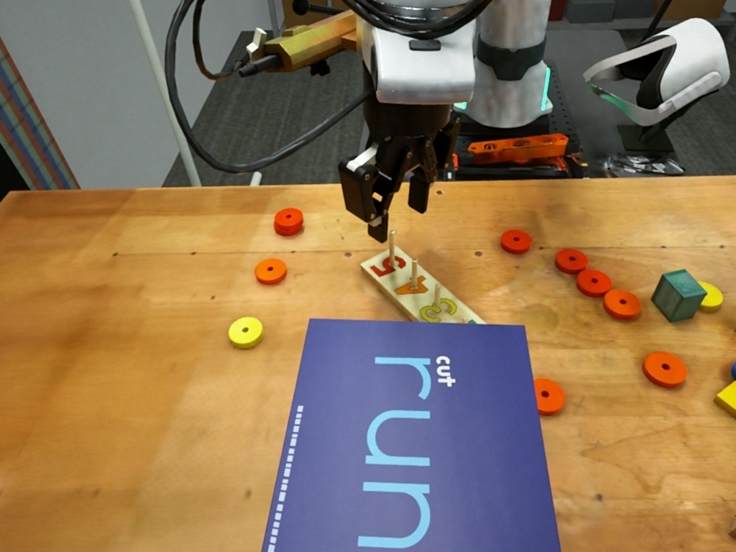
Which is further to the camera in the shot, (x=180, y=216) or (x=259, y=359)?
(x=180, y=216)

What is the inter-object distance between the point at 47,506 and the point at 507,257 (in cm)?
52.7

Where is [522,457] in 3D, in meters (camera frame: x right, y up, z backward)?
(0.098, -0.115, -0.335)

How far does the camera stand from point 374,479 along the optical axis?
33.0 centimetres

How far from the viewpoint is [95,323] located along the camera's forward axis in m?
0.59

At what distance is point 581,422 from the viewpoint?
48.2 centimetres

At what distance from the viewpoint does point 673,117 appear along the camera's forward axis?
0.91m

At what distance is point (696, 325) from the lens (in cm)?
55.3

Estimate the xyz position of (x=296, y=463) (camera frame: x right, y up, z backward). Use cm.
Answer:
(-4.6, -12.1, -33.9)

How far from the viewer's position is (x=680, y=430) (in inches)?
18.59

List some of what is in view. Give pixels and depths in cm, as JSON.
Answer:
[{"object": "red disc", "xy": [599, 279], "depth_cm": 59.1}, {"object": "orange disc", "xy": [669, 364], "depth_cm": 50.9}, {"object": "numbered peg board", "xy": [408, 274], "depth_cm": 60.9}, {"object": "headset", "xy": [663, 56], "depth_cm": 89.0}, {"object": "green block", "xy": [668, 296], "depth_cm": 54.8}]

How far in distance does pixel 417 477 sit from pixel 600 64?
0.90 m

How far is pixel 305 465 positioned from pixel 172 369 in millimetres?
264

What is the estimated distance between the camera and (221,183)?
227.0 cm

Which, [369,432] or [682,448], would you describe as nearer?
[369,432]

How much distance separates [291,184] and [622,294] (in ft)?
5.97

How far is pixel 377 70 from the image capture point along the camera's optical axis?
1.135ft

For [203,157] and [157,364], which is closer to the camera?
[203,157]
